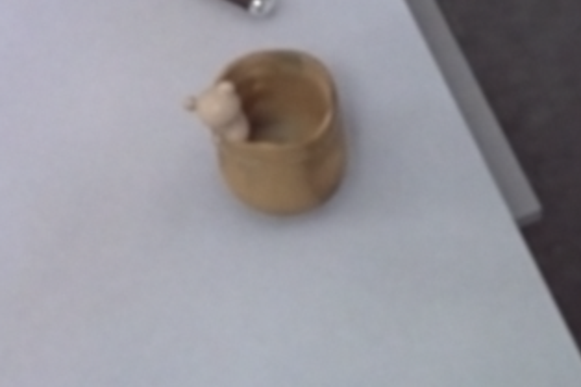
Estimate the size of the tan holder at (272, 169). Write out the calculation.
Real size ≈ 10.2 cm
Opposite edges: (239, 57), (318, 207)
Apparent size = √((318 − 239)² + (207 − 57)²) = 170 px
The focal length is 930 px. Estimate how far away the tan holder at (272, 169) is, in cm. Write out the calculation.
Distance = focal length × real size ÷ apparent size = 930 × 10.2 ÷ 170 = 55.8 cm
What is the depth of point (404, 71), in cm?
61.3
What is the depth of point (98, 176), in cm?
63.0
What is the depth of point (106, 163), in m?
0.634
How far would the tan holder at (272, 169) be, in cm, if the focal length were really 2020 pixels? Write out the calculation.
Distance = focal length × real size ÷ apparent size = 2020 × 10.2 ÷ 170 = 121.2 cm
